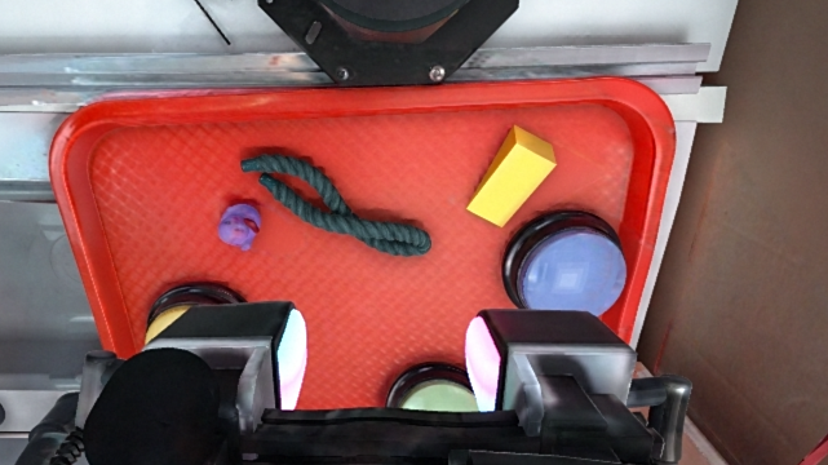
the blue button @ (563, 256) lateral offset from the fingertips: right 12.4 centimetres
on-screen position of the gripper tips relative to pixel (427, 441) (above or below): above
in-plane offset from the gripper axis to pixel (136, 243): left 17.8 centimetres; down 4.0 centimetres
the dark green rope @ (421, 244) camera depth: 35.5 centimetres
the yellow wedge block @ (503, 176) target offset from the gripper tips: right 8.3 centimetres; up 1.3 centimetres; forward 20.7 centimetres
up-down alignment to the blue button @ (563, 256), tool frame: down 3.8 centimetres
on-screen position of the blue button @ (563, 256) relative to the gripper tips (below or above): above
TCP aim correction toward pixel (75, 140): left 19.6 centimetres; up 3.6 centimetres
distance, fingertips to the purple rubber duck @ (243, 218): 22.2 centimetres
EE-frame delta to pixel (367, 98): left 0.7 centimetres; up 6.2 centimetres; forward 20.2 centimetres
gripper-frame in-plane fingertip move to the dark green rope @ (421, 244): right 3.1 centimetres; down 3.7 centimetres
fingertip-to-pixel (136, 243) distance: 29.1 centimetres
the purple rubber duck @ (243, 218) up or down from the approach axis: down
